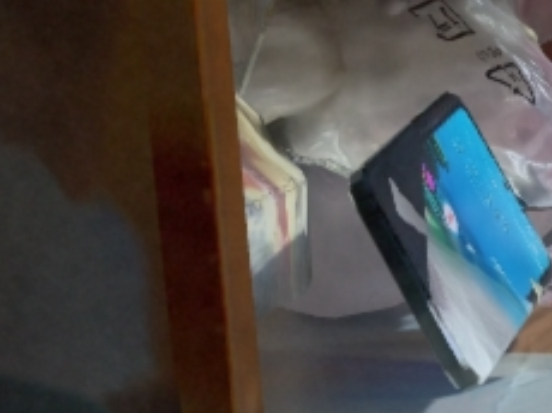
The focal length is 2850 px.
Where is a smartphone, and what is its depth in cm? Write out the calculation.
Pixel: (483, 289)
Edges: (396, 132), (512, 340)
Apparent size = √((512 − 396)² + (340 − 132)²) = 238 px
Actual size ≈ 7.8 cm
Distance = focal length × actual size ÷ apparent size = 2850 × 7.8 ÷ 238 = 93.4 cm
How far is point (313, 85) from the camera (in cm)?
105.7
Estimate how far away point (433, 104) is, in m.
0.99
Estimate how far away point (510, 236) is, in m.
1.00
